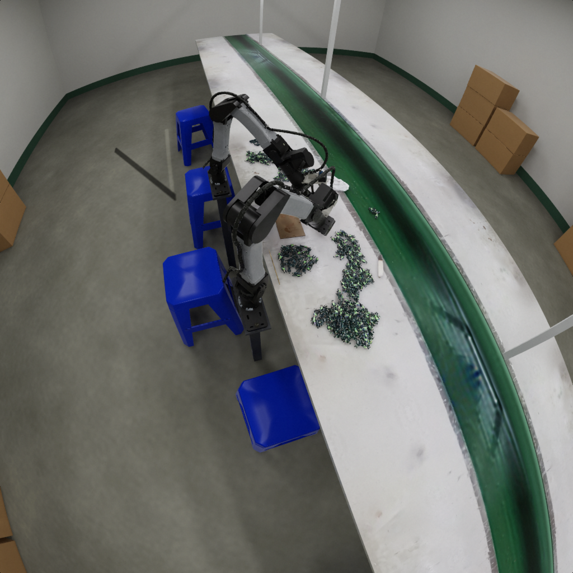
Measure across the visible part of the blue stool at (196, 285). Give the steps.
Real size ~ 40.9 cm
Opposite edges: (188, 251), (208, 328)
Apparent size = sqrt((208 - 188)**2 + (328 - 251)**2) = 80 px
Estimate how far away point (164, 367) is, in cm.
146.8
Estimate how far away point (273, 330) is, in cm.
162.7
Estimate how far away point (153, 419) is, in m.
1.315
